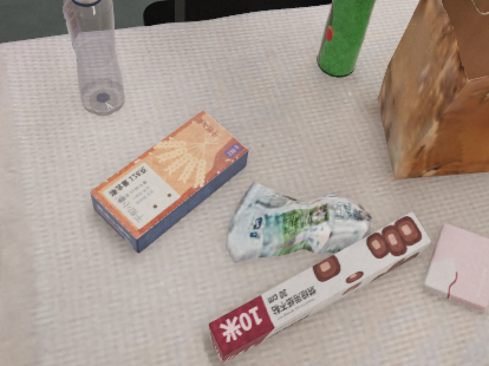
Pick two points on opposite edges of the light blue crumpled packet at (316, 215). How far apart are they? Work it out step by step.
True size ≈ 18.5 cm
Edge pixels: (229, 224), (366, 210)
Size in the image = sqrt((366 - 229)^2 + (224 - 210)^2) = 138 px
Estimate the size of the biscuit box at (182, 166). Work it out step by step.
True size ≈ 20.4 cm
Edge pixels: (110, 226), (227, 130)
Size in the image = sqrt((227 - 110)^2 + (226 - 130)^2) = 151 px
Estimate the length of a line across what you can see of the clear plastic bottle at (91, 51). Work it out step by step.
True size ≈ 5.1 cm
Edge pixels: (75, 54), (115, 49)
Size in the image = sqrt((115 - 75)^2 + (54 - 49)^2) = 40 px
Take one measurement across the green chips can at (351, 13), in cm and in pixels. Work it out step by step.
True size ≈ 6.1 cm
Edge pixels: (330, 8), (370, 18)
Size in the image = sqrt((370 - 330)^2 + (18 - 8)^2) = 41 px
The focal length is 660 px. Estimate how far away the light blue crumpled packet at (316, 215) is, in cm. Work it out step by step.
Distance from the camera = focal length * true size / size in the image = 660 * 18.5 / 138 = 88.5 cm
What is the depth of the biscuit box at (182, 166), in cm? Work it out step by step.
Distance from the camera = focal length * true size / size in the image = 660 * 20.4 / 151 = 89.2 cm
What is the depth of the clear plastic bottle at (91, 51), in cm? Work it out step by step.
Distance from the camera = focal length * true size / size in the image = 660 * 5.1 / 40 = 84.1 cm
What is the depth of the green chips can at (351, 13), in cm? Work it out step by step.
Distance from the camera = focal length * true size / size in the image = 660 * 6.1 / 41 = 98.2 cm
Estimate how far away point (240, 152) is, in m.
0.915
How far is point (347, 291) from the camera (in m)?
0.853
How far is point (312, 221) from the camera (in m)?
0.881
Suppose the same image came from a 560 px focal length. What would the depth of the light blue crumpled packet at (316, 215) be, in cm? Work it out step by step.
Distance from the camera = focal length * true size / size in the image = 560 * 18.5 / 138 = 75.1 cm
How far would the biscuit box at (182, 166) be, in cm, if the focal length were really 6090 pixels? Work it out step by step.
Distance from the camera = focal length * true size / size in the image = 6090 * 20.4 / 151 = 822.8 cm
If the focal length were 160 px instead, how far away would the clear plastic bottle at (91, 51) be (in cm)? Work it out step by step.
Distance from the camera = focal length * true size / size in the image = 160 * 5.1 / 40 = 20.4 cm
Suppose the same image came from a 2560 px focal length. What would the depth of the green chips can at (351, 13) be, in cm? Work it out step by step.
Distance from the camera = focal length * true size / size in the image = 2560 * 6.1 / 41 = 380.9 cm
